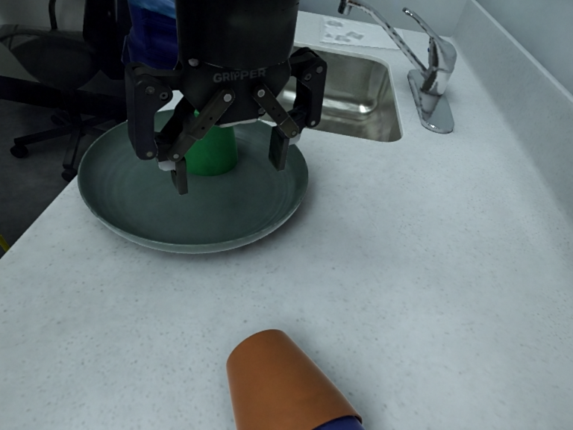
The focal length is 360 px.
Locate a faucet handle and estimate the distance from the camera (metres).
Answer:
[440,55], 0.626 metres

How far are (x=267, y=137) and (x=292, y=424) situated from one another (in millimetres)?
368

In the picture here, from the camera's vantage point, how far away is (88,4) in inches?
51.43

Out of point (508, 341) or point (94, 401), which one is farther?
point (508, 341)

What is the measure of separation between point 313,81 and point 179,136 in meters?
0.109

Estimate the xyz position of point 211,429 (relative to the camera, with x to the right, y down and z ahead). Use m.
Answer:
(-0.053, 0.151, 0.255)

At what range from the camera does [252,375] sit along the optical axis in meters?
0.230

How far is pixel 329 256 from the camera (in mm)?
384

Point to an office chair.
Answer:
(55, 50)

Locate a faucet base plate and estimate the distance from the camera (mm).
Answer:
[427,104], 647 mm

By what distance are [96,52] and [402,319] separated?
1568 mm

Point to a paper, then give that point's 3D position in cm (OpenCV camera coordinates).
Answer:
(351,29), at (17.1, -49.1, 95.8)

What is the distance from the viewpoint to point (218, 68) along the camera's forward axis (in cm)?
23.4

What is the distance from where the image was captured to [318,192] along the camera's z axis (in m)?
0.459

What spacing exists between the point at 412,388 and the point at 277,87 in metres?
0.261

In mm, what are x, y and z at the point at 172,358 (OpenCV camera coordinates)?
(-90, 114, 287)

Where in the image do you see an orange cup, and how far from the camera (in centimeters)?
(268, 399), 21.3 centimeters

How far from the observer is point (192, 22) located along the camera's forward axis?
202mm

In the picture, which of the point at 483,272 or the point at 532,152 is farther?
the point at 532,152

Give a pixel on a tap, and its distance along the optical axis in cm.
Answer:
(436, 79), 65.5 cm

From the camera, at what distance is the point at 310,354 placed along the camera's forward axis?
30.3cm

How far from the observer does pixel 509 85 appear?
0.682m
